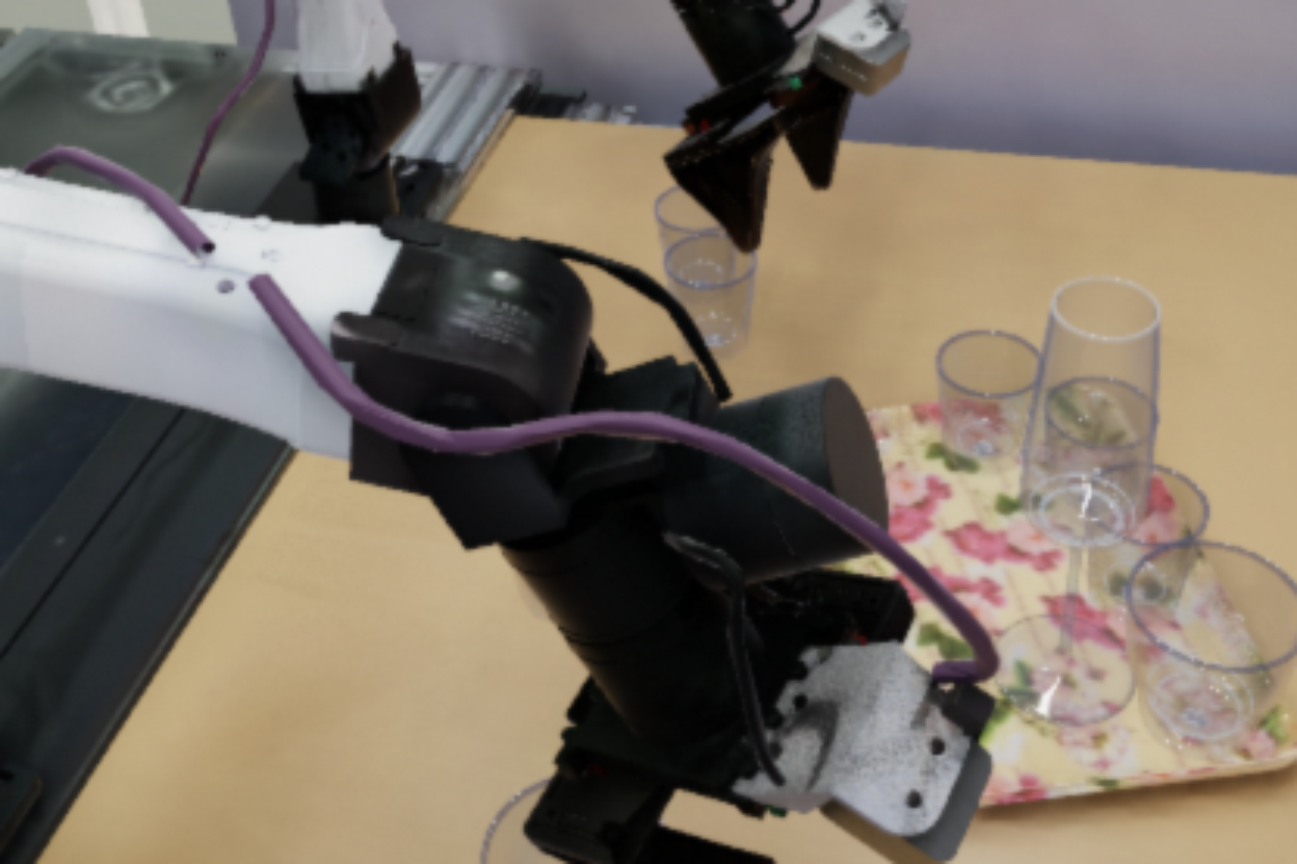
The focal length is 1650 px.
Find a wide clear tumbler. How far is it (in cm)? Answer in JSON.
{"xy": [1229, 612], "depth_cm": 85.2}
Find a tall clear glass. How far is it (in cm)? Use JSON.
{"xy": [1074, 463], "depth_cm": 77.4}
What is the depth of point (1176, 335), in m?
1.122
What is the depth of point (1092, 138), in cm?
136.3
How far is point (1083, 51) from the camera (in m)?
1.323
